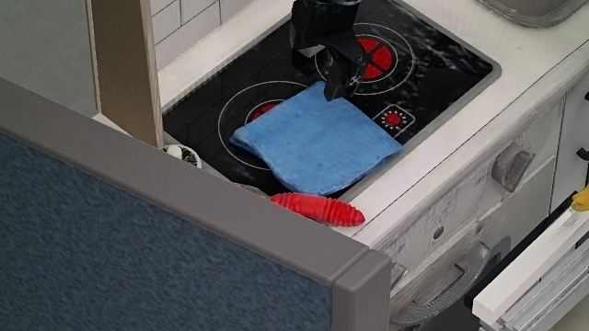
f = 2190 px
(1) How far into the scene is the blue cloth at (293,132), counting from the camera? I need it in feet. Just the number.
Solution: 6.4
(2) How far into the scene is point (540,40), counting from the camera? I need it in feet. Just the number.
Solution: 6.7
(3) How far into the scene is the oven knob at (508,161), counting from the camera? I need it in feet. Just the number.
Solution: 6.6
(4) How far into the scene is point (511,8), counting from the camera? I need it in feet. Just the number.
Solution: 6.8
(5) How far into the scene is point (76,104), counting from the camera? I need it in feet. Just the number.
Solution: 8.9
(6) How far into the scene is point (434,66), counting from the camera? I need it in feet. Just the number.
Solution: 6.6
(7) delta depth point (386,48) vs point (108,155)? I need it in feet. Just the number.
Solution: 1.3
